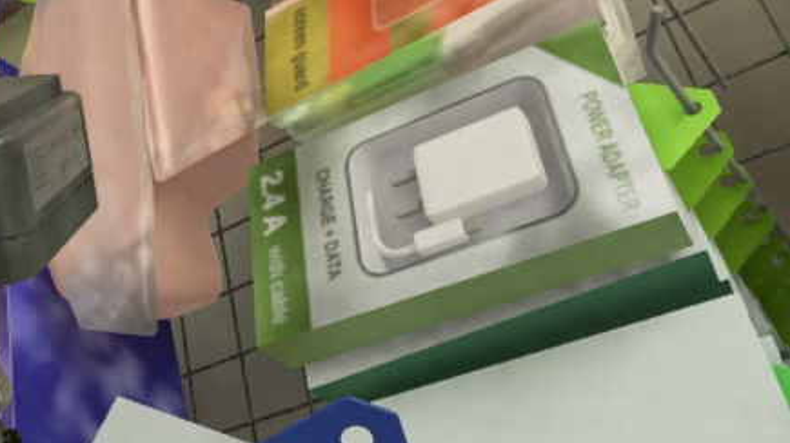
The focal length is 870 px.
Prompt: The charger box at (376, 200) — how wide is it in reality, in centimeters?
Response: Around 9.2 cm

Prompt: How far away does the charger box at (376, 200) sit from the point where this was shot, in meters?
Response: Around 0.342 m

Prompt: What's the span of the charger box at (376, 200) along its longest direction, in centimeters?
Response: Around 18.4 cm

